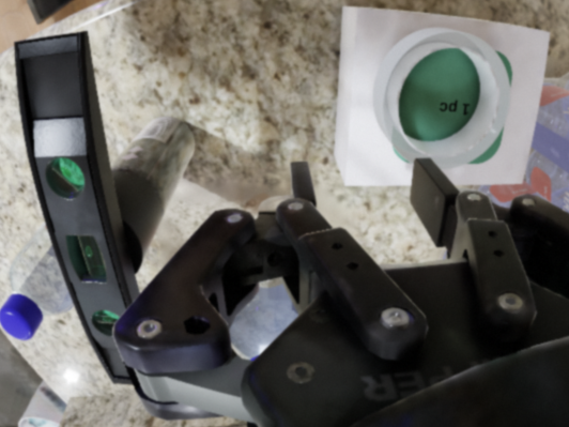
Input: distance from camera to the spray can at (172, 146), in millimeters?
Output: Depth: 310 mm.
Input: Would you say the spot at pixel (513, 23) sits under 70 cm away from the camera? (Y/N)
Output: Y.
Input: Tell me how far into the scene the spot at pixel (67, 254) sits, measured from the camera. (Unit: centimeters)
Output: 20.1 cm from the camera.
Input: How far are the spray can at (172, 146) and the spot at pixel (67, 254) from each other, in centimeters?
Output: The distance is about 13.6 cm.
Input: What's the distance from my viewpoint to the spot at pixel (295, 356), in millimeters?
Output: It's 77 mm away.
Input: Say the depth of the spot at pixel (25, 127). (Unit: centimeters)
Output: I'd estimate 16.7 cm.
